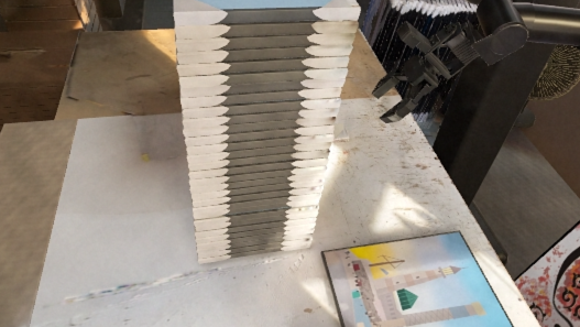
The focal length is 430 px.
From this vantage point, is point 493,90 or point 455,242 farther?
point 493,90

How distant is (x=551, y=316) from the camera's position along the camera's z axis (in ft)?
4.440

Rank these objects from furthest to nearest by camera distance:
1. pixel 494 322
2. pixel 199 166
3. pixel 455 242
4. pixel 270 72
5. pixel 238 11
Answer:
pixel 455 242, pixel 494 322, pixel 199 166, pixel 270 72, pixel 238 11

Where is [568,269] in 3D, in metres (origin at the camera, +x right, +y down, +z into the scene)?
(0.868, 0.330, 1.307)

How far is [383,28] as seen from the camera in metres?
2.012

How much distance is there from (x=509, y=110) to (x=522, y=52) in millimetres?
224

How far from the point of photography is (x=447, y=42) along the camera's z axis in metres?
0.916

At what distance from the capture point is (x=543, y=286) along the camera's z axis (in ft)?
4.561

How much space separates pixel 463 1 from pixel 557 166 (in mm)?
1098

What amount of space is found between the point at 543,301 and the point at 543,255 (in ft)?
0.482

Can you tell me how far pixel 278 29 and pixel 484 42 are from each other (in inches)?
19.71

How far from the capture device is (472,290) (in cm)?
90.4

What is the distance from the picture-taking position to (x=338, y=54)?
2.056 feet

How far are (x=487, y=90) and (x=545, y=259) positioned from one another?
60.4 centimetres

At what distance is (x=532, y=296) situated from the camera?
1.429 metres

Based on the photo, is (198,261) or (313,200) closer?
(313,200)

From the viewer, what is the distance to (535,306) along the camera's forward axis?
55.68 inches

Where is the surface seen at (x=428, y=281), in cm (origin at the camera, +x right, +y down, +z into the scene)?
(29.8, 25.3, 91.5)

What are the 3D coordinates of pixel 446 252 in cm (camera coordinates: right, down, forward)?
(35.6, 20.3, 96.7)

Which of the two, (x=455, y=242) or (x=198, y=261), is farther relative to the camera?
(x=455, y=242)

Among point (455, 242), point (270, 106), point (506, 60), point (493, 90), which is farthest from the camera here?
point (493, 90)

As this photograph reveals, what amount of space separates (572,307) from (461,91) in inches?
29.48

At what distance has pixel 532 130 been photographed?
2.548 m
